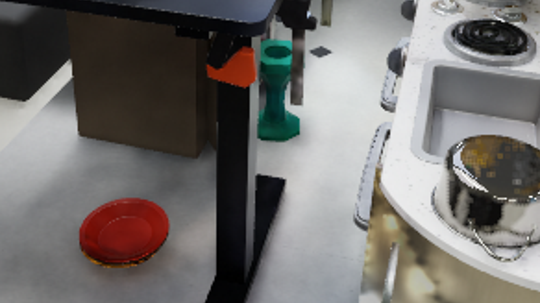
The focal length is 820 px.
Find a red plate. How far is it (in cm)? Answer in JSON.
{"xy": [113, 239], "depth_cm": 162.3}
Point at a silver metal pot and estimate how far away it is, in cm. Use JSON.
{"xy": [485, 169], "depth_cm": 84.1}
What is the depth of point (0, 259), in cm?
159.5
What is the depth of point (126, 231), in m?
1.639
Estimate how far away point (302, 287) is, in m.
1.559
